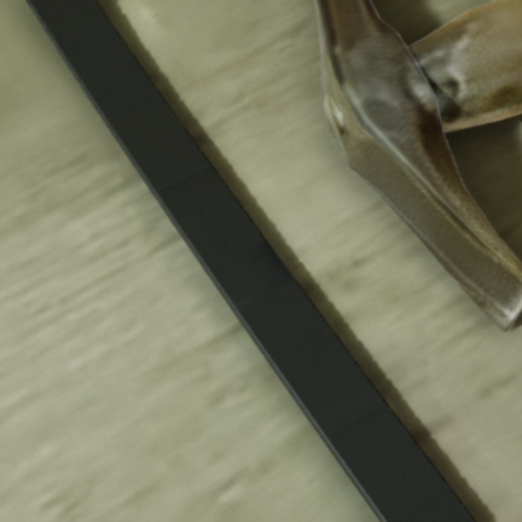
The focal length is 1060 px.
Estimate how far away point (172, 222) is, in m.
0.26
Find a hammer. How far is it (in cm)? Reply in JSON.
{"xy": [446, 77], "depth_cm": 25.4}
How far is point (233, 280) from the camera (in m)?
0.25
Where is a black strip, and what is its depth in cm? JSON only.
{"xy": [378, 447], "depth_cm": 23.1}
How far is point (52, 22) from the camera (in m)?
0.29
